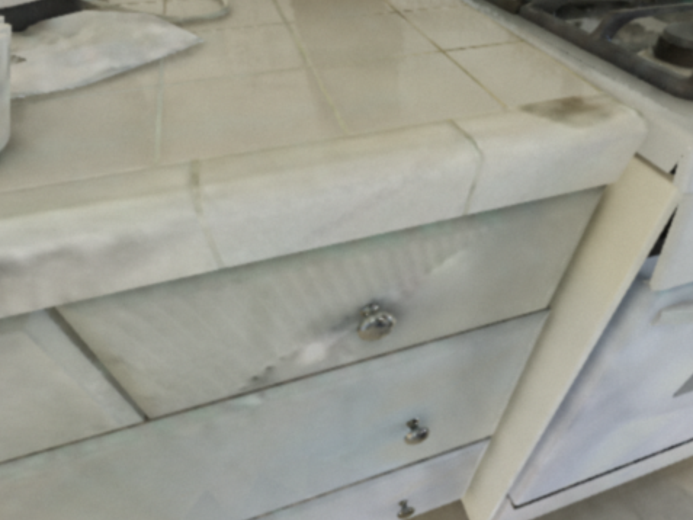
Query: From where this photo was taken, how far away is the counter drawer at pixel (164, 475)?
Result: 421mm
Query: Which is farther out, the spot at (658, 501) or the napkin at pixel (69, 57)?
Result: the spot at (658, 501)
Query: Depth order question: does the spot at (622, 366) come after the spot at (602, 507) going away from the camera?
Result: no
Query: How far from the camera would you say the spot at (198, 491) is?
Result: 466mm
